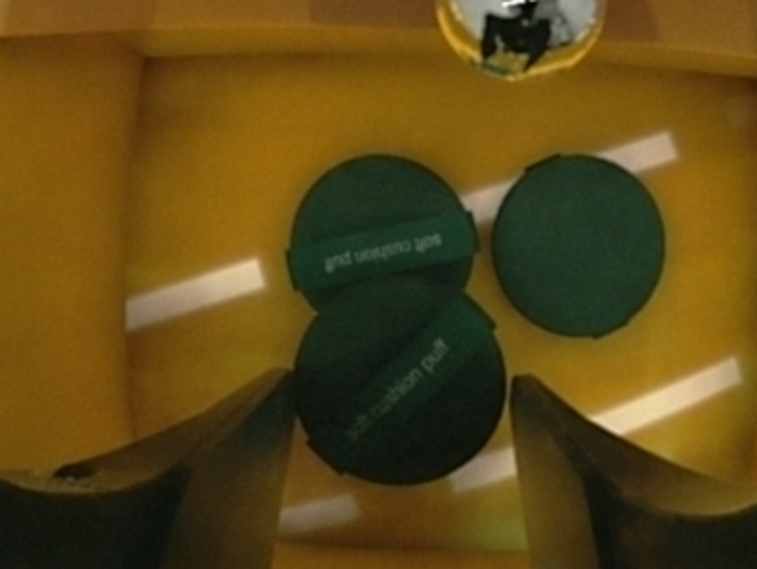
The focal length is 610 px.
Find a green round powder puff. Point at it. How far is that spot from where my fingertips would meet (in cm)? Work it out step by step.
Where the fingertips would meet: pixel (397, 369), depth ≈ 13.9 cm
Green round powder puff: pixel (416, 344), depth ≈ 13.8 cm
Ahead = object depth − fingertip depth = 13.8 − 13.9 = -0.1 cm
Right of the fingertips ≈ 0.5 cm
Down from the fingertips ≈ -0.6 cm
Distance = √(ahead² + right² + down²) = √((-0.1)² + 0.5² + (-0.6)²) = 0.8 cm
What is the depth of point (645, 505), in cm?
6.0
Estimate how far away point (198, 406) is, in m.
0.173
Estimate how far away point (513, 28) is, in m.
0.063
